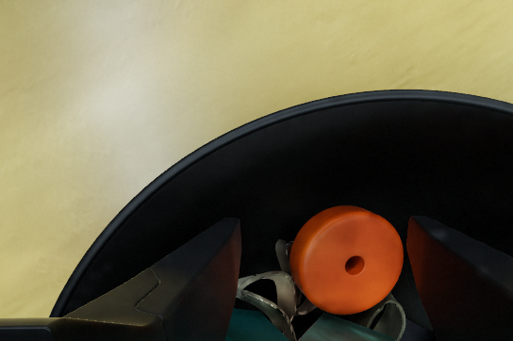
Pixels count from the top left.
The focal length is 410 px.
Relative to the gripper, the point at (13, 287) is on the left.
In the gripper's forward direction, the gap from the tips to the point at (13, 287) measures three centimetres.
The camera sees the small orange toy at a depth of thirteen centimetres.
